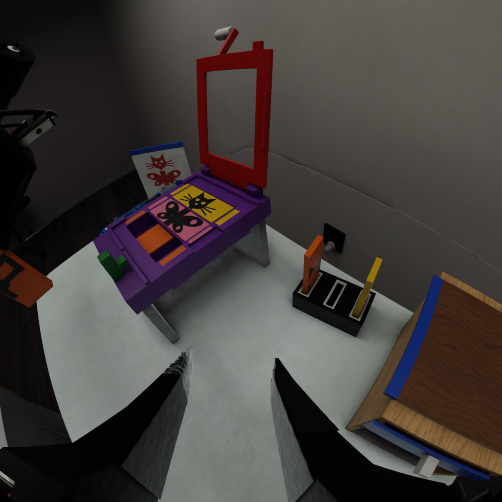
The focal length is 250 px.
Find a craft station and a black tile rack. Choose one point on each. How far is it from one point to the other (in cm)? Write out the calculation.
Craft station: pixel (131, 244), depth ≈ 26.5 cm
Black tile rack: pixel (330, 291), depth ≈ 29.0 cm
Gap across the image ≈ 23.9 cm
Depth gap = 29.0 - 26.5 = 2.5 cm
Total distance = √(gap across the image² + depth gap²) = √(23.9² + 2.5²) = 24.0 cm
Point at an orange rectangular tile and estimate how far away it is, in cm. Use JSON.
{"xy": [13, 275], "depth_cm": 12.3}
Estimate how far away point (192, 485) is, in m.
0.176
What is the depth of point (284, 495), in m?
0.162
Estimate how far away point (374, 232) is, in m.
0.680
